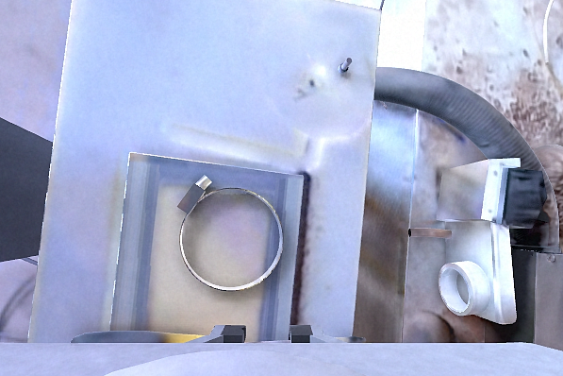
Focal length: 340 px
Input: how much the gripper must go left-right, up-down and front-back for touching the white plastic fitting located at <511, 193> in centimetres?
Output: 30.2 to the right; 9.0 up; 26.5 forward
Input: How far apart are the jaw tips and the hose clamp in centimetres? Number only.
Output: 13.1
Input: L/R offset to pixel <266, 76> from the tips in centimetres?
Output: 0.6 to the left
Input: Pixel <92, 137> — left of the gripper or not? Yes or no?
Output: Yes
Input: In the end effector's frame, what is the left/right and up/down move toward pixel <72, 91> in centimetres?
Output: 15.6 to the left; 15.8 up
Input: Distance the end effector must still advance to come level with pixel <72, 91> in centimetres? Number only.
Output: 9.7
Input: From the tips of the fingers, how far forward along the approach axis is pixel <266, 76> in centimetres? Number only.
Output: 12.2
